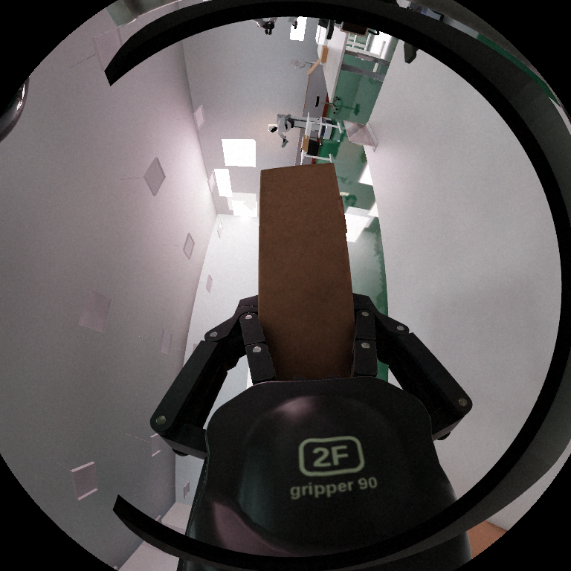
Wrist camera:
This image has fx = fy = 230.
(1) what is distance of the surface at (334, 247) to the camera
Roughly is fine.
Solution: about 5 inches
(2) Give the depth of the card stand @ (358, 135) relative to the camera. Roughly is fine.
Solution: about 28 inches
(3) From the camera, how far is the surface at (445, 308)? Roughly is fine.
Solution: about 14 inches
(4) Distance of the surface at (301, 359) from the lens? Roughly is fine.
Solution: about 4 inches
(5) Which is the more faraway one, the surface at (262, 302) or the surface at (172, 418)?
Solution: the surface at (262, 302)
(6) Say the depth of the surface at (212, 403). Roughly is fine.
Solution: about 4 inches
